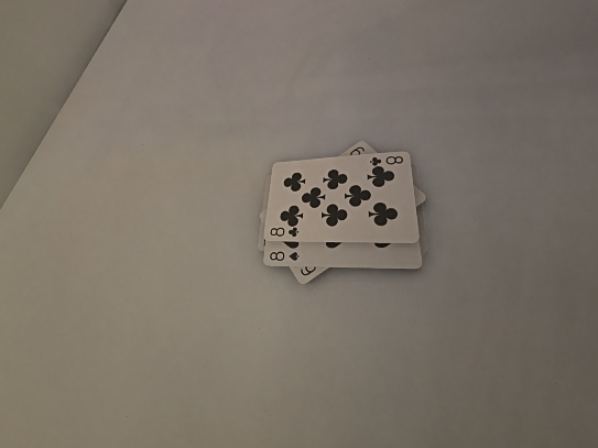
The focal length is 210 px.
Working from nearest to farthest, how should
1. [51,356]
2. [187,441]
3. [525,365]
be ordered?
[525,365]
[187,441]
[51,356]

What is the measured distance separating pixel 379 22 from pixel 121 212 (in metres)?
0.27

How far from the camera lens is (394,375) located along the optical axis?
10.1 centimetres

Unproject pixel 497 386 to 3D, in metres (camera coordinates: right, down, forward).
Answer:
(0.082, 0.068, 0.093)

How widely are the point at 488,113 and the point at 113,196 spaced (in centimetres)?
29.2

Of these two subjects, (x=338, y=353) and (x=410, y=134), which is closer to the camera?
(x=338, y=353)

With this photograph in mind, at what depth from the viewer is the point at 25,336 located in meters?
0.16

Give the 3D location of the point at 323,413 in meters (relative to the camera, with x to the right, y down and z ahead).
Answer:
(0.011, 0.090, 0.103)

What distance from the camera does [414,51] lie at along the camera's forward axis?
15.8cm

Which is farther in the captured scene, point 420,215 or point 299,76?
point 299,76

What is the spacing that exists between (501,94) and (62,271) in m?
0.35

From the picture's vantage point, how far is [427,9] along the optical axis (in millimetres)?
168

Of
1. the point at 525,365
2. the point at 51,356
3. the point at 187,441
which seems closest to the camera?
the point at 525,365

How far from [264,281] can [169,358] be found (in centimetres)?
7.6

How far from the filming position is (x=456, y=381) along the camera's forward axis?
0.10 meters

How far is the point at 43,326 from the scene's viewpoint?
162 mm

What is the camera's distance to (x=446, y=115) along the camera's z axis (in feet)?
0.45

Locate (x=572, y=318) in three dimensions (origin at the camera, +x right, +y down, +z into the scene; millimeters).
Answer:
(113, 39, 94)

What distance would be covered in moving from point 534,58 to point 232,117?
20.7cm

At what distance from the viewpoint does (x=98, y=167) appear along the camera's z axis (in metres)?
0.21

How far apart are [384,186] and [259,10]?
0.832ft

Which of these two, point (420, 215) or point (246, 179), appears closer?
point (420, 215)

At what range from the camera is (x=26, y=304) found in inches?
6.87
